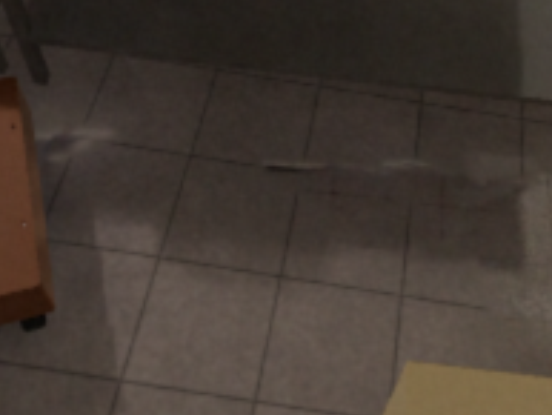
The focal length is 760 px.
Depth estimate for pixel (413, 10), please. 7.7 ft.
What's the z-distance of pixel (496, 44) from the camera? 7.5 ft.
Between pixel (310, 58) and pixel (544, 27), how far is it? 2.5 ft.
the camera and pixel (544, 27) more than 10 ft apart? Nope.
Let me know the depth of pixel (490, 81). 7.2 ft.
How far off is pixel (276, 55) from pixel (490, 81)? 2.1 ft.
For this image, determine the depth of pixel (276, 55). 7.4 ft.
